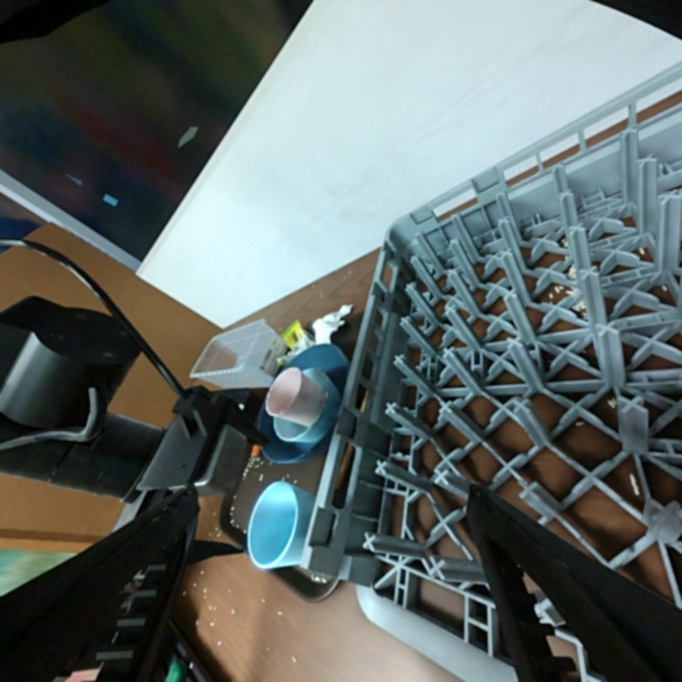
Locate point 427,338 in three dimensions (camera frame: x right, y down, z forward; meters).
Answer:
(0.107, -0.004, 0.331)

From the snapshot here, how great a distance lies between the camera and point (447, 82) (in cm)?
38.6

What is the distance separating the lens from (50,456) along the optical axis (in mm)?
180

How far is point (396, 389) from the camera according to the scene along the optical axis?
35.0 cm

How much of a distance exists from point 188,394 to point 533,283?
1.288 ft

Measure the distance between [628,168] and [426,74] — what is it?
291 mm

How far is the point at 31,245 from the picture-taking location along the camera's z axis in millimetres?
183

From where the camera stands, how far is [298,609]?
30.5 cm

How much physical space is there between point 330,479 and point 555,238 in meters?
0.383

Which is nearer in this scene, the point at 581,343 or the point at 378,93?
the point at 581,343

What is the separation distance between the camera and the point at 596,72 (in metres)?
0.347

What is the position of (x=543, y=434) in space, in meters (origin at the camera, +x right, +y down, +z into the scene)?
(0.155, 0.072, 0.205)

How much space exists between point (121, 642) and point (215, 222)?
78.7 cm

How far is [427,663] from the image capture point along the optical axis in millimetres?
215

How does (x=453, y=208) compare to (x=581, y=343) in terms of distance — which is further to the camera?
(x=453, y=208)

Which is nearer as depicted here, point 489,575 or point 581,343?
point 489,575

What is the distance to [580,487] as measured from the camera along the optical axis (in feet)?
0.634
